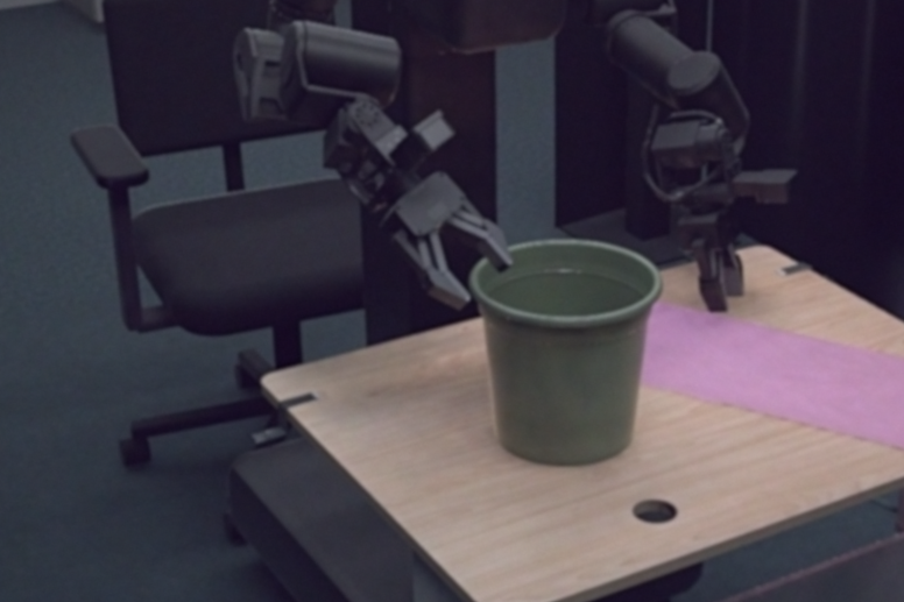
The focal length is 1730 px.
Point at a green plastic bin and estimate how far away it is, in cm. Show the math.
Position in the image: (545, 304)
Edge pixels: (566, 240), (566, 466)
Span in pixels = 466 - 240 = 226 px
Real span ≈ 27.4 cm
Distance = focal length × real span / span in pixels = 1730 × 27.4 / 226 = 209.7 cm
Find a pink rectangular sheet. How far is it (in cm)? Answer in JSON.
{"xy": [846, 372], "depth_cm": 217.5}
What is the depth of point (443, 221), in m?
1.865
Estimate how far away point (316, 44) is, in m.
1.868
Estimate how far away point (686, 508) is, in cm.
189.2
